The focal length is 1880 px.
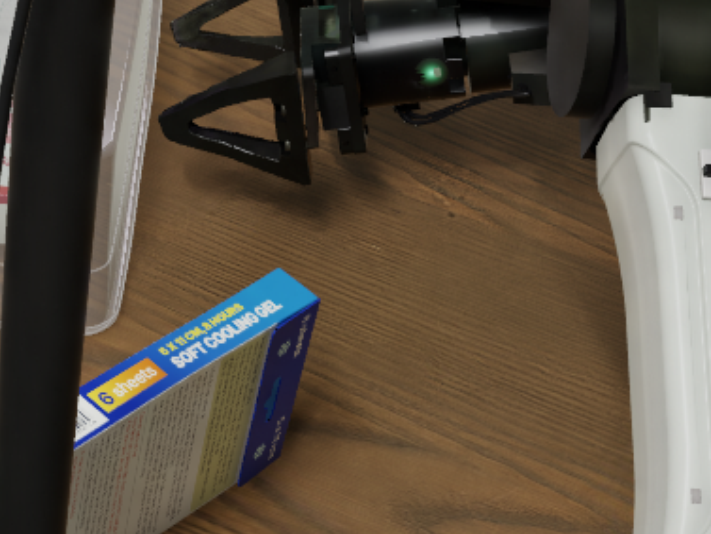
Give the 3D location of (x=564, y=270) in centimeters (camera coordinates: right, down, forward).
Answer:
(11.3, 0.2, 101.3)

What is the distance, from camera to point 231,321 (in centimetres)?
78.5

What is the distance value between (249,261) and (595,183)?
222 mm

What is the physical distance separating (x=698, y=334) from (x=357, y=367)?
0.32 metres

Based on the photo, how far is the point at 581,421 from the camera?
924 mm

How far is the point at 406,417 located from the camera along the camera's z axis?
35.71 inches

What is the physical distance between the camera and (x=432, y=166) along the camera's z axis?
1.07 metres

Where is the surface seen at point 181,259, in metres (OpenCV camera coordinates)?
(-0.089, -0.004, 0.972)

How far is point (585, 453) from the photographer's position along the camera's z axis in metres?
0.91

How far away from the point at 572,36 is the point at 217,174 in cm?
37.5

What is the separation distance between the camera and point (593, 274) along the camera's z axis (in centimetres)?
101.4

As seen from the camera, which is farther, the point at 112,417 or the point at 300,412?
the point at 300,412

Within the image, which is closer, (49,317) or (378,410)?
(49,317)

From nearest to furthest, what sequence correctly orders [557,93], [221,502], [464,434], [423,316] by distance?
[557,93] → [221,502] → [464,434] → [423,316]

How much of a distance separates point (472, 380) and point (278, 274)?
0.16m

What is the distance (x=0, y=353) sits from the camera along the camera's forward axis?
57.3 centimetres

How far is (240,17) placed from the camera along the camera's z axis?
3.785 ft
